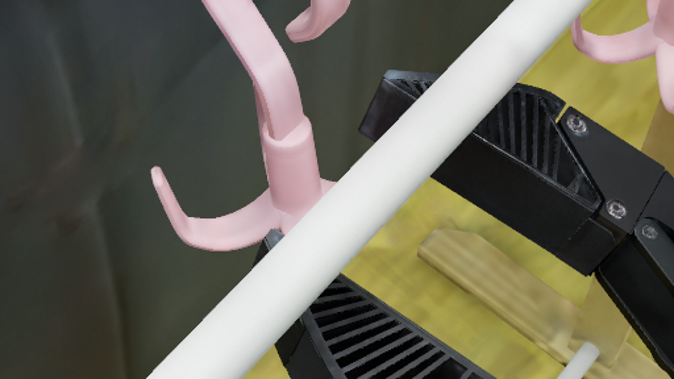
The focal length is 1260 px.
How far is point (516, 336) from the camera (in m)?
0.756
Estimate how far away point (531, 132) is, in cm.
31.9
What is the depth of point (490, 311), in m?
0.764
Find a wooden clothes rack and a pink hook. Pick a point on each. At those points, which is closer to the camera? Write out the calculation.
Wooden clothes rack: at (477, 80), depth ≈ 25.9 cm
Pink hook: at (281, 103), depth ≈ 29.4 cm
Compare the depths: 25.9 < 29.4
Closer: wooden clothes rack
